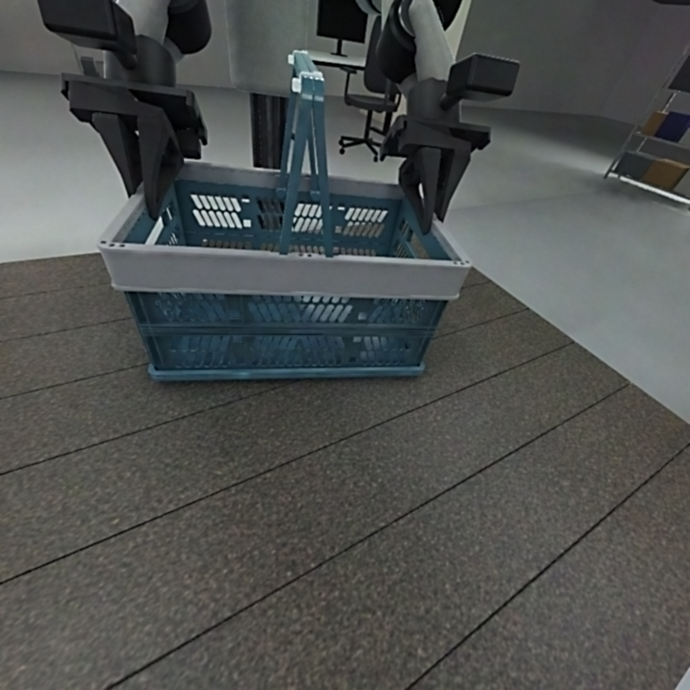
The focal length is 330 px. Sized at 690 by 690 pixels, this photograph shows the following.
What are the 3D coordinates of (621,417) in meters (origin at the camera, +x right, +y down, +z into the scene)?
(0.331, 0.087, 0.398)

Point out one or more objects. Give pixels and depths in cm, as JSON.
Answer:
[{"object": "blue crate", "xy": [334, 324], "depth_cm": 32.3}]

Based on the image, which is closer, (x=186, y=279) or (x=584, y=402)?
(x=186, y=279)

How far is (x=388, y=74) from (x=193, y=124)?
0.21 metres

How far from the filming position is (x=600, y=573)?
0.887 feet

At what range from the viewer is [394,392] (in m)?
0.38

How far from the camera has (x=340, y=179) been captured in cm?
40.7

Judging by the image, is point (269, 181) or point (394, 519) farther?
point (269, 181)

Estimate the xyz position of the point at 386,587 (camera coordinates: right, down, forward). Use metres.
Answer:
(0.031, 0.178, 0.244)

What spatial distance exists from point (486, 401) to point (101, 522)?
380 millimetres

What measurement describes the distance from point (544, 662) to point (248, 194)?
1.648 feet

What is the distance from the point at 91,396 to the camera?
32.4 centimetres

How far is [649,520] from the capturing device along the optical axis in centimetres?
30.9

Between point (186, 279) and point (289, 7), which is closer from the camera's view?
point (186, 279)

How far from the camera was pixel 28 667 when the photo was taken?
19.3 cm

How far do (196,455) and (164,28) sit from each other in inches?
14.93

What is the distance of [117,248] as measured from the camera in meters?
0.23

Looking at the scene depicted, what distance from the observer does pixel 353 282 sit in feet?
0.94
